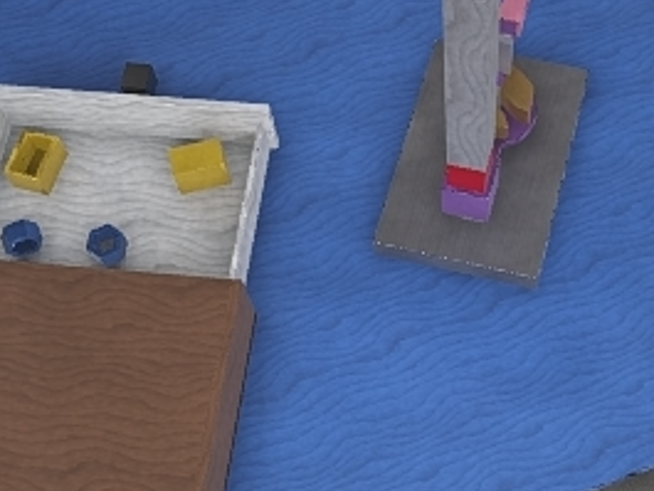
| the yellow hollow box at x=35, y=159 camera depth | 755 mm |
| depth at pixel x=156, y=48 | 804 mm |
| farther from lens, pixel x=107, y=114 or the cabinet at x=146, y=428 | pixel x=107, y=114 |
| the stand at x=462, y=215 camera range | 695 mm |
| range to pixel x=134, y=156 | 753 mm |
